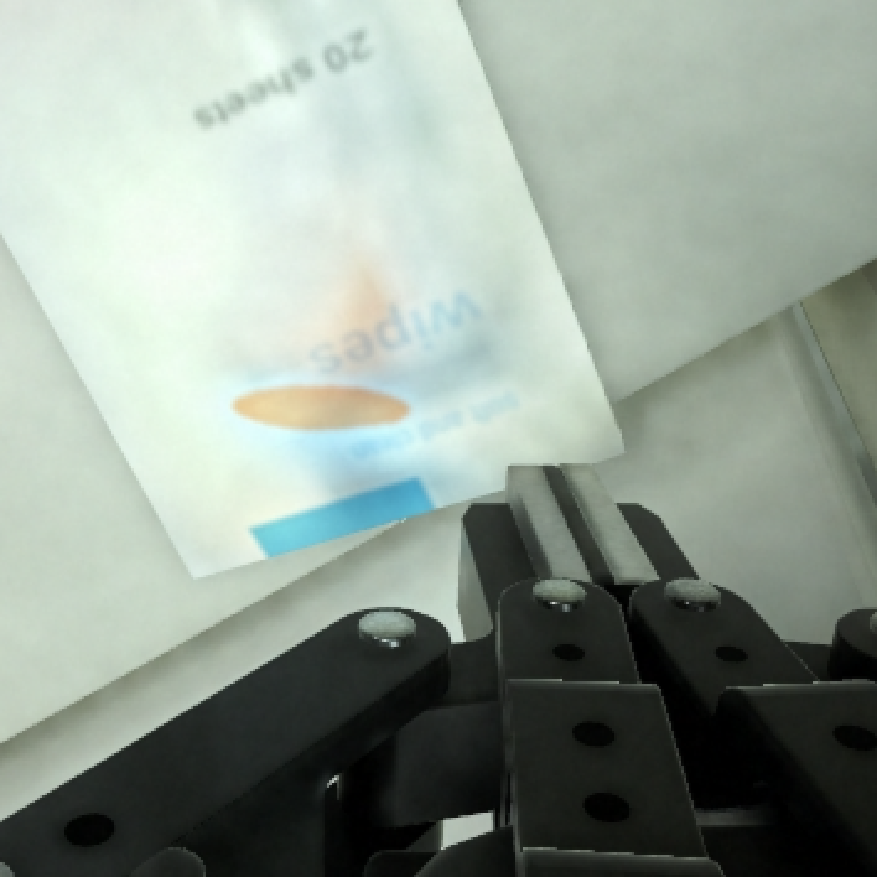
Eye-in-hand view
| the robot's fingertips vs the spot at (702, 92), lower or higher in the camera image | lower |
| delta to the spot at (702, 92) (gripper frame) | right by 5.2 cm; up by 5.1 cm; forward by 12.1 cm |
